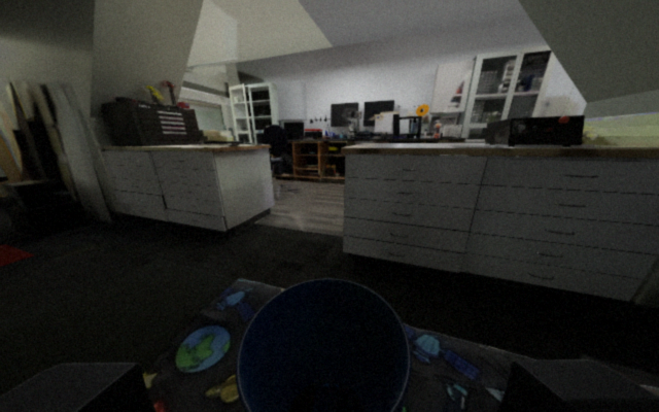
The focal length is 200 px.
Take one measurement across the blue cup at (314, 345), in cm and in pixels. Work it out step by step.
Actual size ≈ 7.5 cm
Edge pixels: (240, 345), (410, 345)
Size in the image = 410 - 240 = 170 px
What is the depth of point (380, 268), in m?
1.474
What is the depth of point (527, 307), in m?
1.124
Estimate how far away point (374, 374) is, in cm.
11.5
